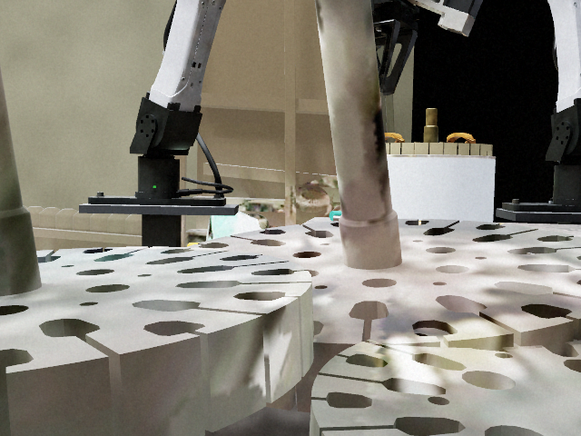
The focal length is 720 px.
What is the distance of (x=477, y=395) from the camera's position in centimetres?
10.8

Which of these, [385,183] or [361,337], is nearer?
[361,337]

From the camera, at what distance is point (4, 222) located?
0.131m

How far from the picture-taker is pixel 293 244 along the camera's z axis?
0.716ft

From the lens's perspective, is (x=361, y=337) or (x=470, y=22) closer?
(x=361, y=337)

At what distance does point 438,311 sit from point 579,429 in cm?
5.1

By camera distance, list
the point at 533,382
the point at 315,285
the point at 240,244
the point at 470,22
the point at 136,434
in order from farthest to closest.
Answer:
the point at 470,22 > the point at 240,244 > the point at 315,285 > the point at 533,382 > the point at 136,434

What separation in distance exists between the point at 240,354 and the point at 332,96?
0.287ft

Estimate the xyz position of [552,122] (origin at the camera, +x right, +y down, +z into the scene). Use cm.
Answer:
(38.7, -14.2, 107.5)

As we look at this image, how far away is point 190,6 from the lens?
982 millimetres

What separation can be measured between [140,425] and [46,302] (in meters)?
0.041

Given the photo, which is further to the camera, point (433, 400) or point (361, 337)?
point (361, 337)

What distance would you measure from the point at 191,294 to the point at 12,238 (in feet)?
0.118

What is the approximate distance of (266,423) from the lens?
0.202 meters

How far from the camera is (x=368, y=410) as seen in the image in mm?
100

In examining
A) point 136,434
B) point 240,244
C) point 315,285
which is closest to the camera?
point 136,434

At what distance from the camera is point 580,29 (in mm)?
1045

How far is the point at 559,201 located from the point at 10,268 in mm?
1032

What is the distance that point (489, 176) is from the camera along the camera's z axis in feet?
2.386

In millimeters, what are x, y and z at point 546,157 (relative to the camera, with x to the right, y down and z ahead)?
(381, -90, 1081)

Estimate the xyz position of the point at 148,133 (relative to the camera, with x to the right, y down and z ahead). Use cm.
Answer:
(-20.3, -12.0, 102.4)

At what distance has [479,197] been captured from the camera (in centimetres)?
71.6

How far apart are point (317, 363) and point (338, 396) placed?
27 millimetres
